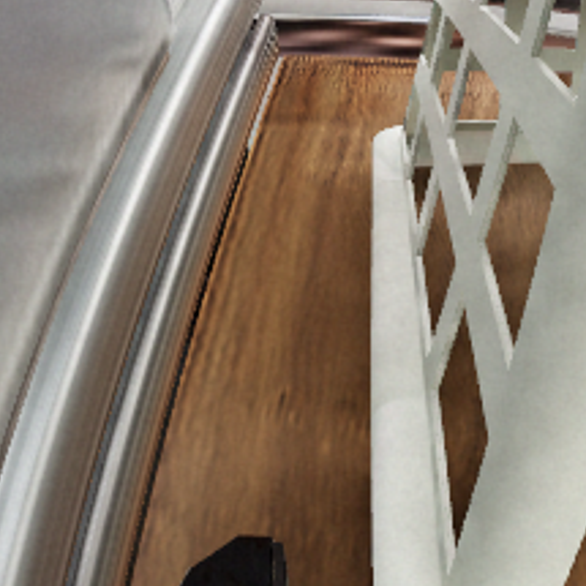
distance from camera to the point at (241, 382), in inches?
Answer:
5.8 inches
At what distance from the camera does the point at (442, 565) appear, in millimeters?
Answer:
57 millimeters
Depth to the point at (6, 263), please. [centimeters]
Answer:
10.3 centimeters
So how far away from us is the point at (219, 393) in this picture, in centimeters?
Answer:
14.8 centimeters
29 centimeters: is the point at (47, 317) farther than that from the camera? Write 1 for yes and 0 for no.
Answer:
0
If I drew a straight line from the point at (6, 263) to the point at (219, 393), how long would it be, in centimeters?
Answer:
5.9 centimeters
